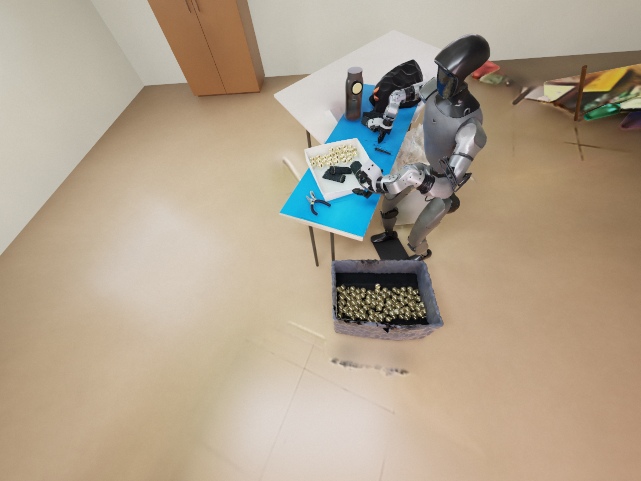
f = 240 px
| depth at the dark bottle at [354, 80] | 124 cm |
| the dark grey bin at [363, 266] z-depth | 143 cm |
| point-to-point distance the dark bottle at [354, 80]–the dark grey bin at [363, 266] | 101 cm |
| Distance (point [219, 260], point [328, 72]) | 166 cm |
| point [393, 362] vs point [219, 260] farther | point [219, 260] |
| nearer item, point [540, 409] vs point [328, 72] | point [540, 409] |
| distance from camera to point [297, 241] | 187 cm |
